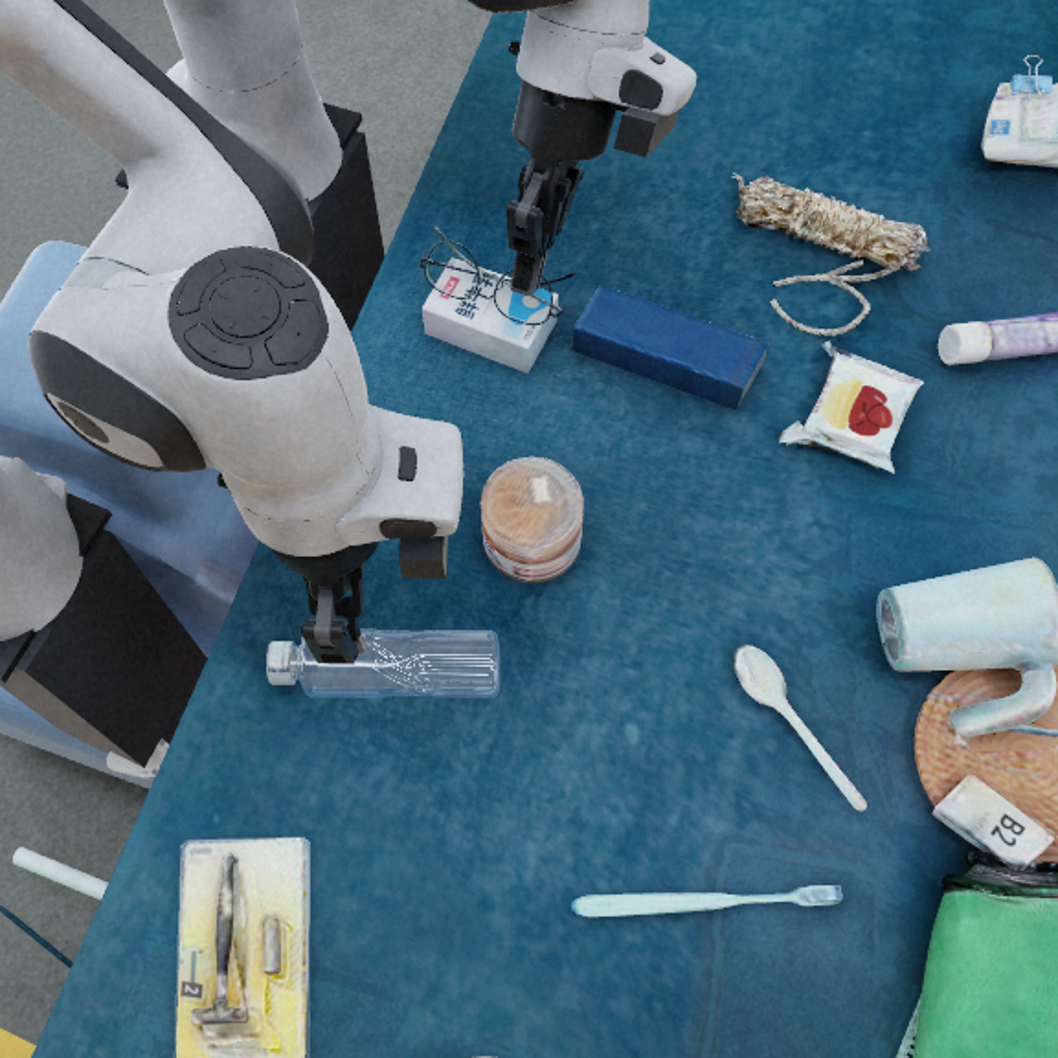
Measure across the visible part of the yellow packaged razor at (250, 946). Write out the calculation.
Real size: about 9.9 cm
Opposite edges: (176, 946), (309, 946)
Size in pixels = 309 - 176 = 133 px
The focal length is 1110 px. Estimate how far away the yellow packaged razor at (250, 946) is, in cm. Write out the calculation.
Depth = focal length * real size / size in pixels = 1110 * 9.9 / 133 = 82.6 cm
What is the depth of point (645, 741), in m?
0.85
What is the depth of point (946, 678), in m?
0.84
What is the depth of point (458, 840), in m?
0.83
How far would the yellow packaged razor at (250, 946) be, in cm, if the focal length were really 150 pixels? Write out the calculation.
Depth = focal length * real size / size in pixels = 150 * 9.9 / 133 = 11.2 cm
